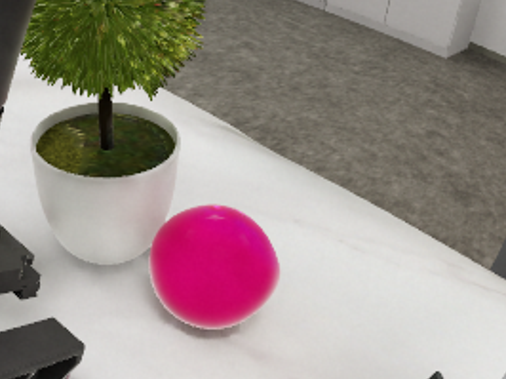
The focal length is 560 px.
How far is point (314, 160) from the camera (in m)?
1.936
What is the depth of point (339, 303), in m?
0.363
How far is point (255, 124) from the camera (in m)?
2.098
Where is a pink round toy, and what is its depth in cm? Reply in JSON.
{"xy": [193, 271], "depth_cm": 28.8}
